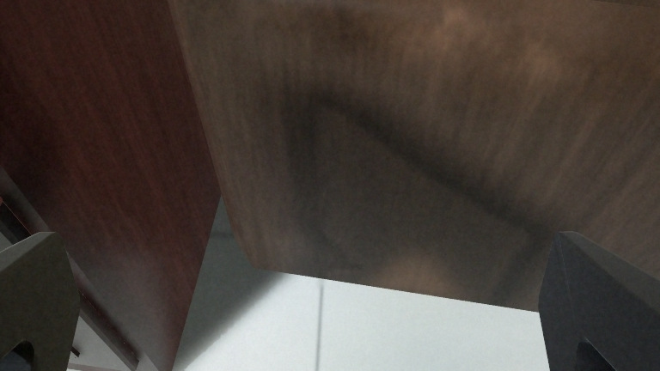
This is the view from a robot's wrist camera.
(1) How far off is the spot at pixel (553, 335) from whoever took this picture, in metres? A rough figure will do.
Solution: 0.09 metres
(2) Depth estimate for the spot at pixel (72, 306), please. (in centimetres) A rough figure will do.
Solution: 9 centimetres
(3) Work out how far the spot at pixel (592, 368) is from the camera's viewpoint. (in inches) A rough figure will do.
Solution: 3 inches
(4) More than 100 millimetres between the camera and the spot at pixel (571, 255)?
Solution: No
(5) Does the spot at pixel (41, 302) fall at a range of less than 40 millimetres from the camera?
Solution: No
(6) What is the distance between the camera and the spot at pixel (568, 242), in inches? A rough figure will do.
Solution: 3 inches
